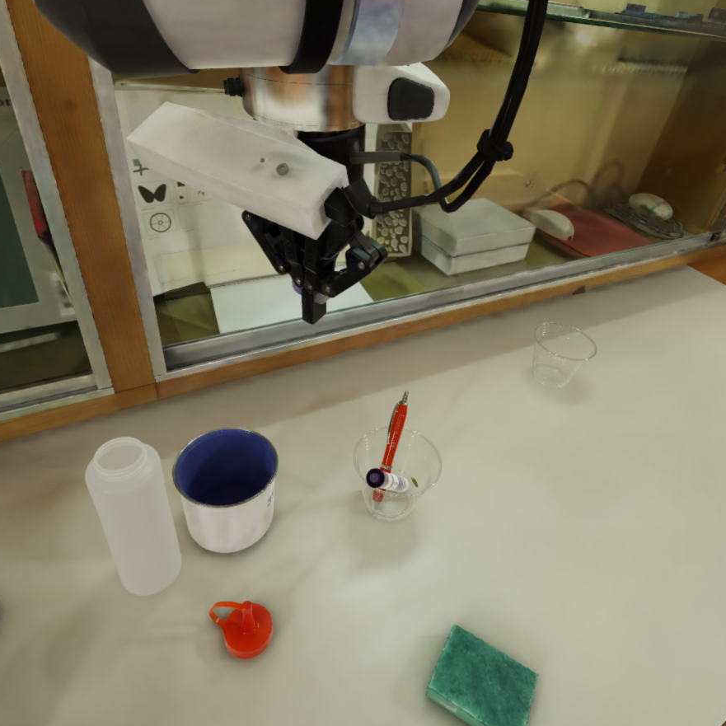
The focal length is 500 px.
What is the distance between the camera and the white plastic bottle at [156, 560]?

17.7 inches

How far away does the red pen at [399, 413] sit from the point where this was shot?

21.9 inches

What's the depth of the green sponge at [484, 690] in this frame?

16.5 inches

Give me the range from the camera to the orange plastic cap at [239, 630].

17.5 inches

